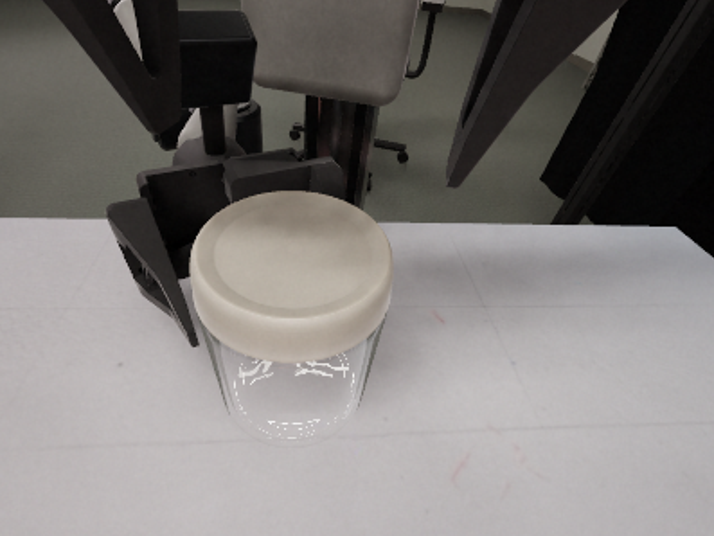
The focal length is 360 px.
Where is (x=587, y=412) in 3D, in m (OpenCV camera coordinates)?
(0.139, 0.088, 0.228)

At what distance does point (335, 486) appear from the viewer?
7.04 inches

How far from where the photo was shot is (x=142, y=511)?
0.159 metres

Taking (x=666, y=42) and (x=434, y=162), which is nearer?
(x=666, y=42)

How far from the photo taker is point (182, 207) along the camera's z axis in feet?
0.721

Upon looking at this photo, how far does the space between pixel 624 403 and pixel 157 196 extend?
0.315 m

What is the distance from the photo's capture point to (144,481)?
16.8 centimetres

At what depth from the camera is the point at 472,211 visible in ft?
5.271

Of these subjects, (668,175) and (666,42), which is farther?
(668,175)

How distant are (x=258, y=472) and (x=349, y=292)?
0.382 ft

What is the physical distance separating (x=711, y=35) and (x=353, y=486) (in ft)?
5.479

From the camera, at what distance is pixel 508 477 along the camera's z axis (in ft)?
0.637

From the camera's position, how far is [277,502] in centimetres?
17.0

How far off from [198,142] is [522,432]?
0.273 m

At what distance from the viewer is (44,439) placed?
0.174 m

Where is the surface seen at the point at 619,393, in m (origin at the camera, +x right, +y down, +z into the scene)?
(0.167, 0.080, 0.242)

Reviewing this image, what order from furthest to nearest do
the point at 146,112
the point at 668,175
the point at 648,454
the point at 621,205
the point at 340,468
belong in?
the point at 621,205 > the point at 668,175 > the point at 648,454 > the point at 340,468 > the point at 146,112
